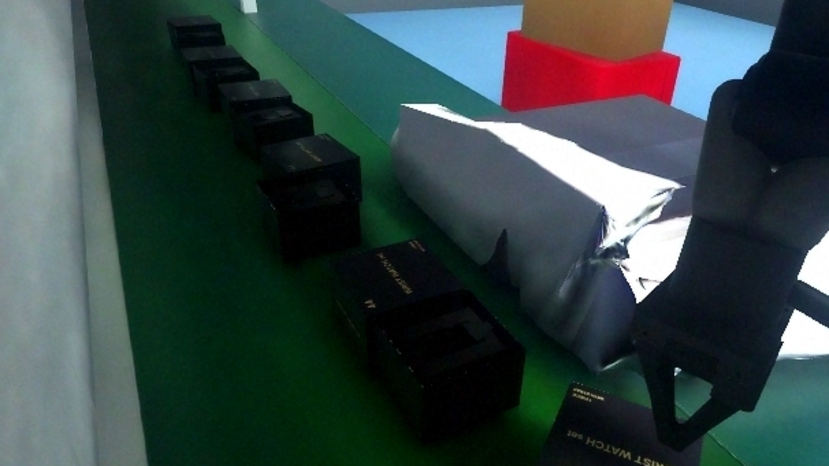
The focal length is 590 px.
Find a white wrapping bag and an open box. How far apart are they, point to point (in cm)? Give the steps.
White wrapping bag: at (501, 167), depth ≈ 59.3 cm
Open box: at (469, 391), depth ≈ 46.3 cm
Difference in the image plane ≈ 19.6 cm
Depth difference = 59.3 − 46.3 = 13.0 cm
Total distance = √(difference in the image plane² + depth difference²) = √(19.6² + 13.0²) = 23.5 cm
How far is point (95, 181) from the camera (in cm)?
80.0
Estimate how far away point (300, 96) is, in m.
1.165
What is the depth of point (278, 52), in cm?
142.6
